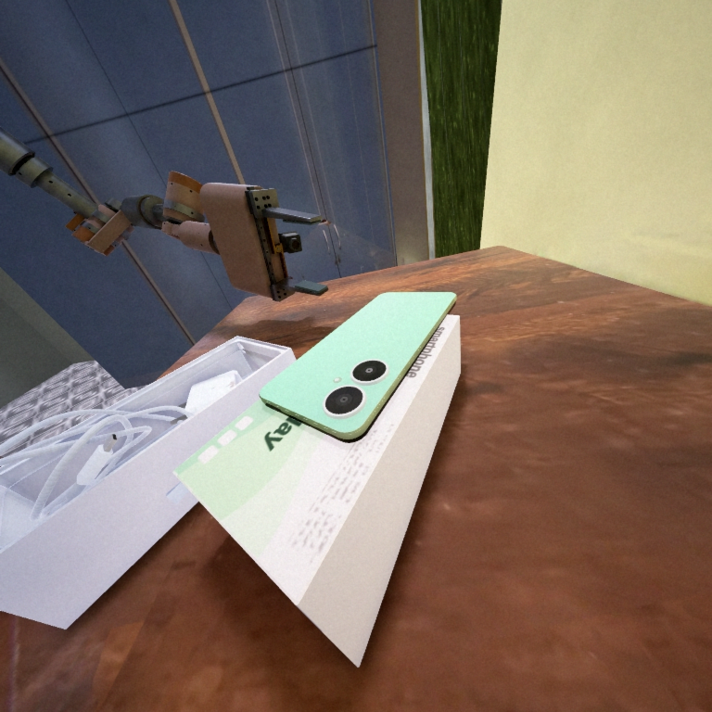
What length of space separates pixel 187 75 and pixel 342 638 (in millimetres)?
1599

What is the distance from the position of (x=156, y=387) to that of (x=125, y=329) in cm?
179.8

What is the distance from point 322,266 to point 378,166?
1.786 ft

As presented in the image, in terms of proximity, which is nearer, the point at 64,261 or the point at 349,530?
the point at 349,530

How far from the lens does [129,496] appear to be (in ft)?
0.425

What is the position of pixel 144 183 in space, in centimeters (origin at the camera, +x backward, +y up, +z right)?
(-107.4, 80.4, -98.5)

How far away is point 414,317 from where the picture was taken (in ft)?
0.596

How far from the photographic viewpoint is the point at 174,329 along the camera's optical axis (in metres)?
1.475

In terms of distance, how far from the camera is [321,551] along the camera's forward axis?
75 millimetres

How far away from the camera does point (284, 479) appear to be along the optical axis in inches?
3.88

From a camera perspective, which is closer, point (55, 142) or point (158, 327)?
point (55, 142)

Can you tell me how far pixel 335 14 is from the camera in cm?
85.3

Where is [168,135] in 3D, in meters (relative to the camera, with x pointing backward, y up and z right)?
(-0.995, 0.948, -0.809)

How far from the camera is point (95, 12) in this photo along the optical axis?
0.814 m

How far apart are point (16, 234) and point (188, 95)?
1120mm

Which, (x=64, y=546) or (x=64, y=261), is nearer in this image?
(x=64, y=546)

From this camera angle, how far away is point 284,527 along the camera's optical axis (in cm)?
8.3
